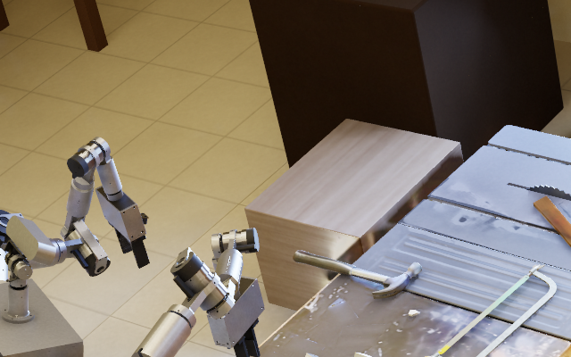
Need depth of the spot at pixel (124, 222) from the camera.
A. 8.06 metres
B. 4.40 metres
B
How do the spot at pixel (543, 186) and the spot at pixel (217, 270) compare, which is closer to the camera?
A. the spot at pixel (217, 270)
B. the spot at pixel (543, 186)
A
Work out whether the spot at pixel (106, 333) or the grey hacksaw at (456, 338) is the more distant one.
A. the grey hacksaw at (456, 338)
B. the spot at pixel (106, 333)
B
The spot at pixel (548, 155) closer than 2 metres to the lens?
A. No
B. Yes
A
Is the spot at pixel (402, 95) or the spot at pixel (449, 330) the nearer one?
A. the spot at pixel (449, 330)
B. the spot at pixel (402, 95)
A
For the log: distance between the grey hacksaw at (456, 338) and the spot at pixel (548, 155)?
A. 0.74 metres
B. 0.38 metres
C. 0.19 metres
D. 0.10 metres
A
Distance from the spot at pixel (106, 333) to the spot at pixel (402, 95)?
A. 2.44 metres
B. 10.61 metres
C. 5.09 metres
D. 1.17 metres
D
